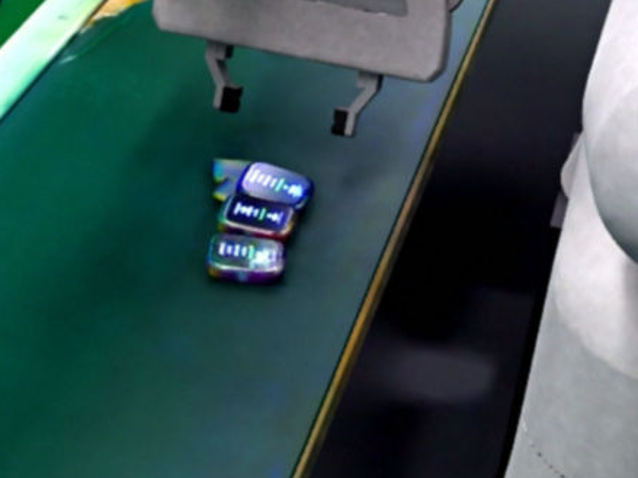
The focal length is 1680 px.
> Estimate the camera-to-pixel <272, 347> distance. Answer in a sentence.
Pixel <272, 347> sits 101.8 centimetres from the camera.
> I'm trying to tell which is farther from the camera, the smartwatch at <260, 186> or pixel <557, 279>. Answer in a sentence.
From the camera's viewpoint, the farther of the smartwatch at <260, 186> and pixel <557, 279> is the smartwatch at <260, 186>.
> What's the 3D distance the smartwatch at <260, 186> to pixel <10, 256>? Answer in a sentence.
distance from the smartwatch at <260, 186> to pixel <10, 256> is roughly 17.9 centimetres
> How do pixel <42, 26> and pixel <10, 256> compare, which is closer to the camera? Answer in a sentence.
Of pixel <42, 26> and pixel <10, 256>, the camera is closer to pixel <10, 256>.
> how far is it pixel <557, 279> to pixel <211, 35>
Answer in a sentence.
distance from pixel <557, 279> to pixel <211, 35> is roughly 47.7 centimetres
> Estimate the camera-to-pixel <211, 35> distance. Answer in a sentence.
The estimated depth of pixel <211, 35> from the camera is 112.8 centimetres.
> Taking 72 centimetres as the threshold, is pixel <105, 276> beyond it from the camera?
yes
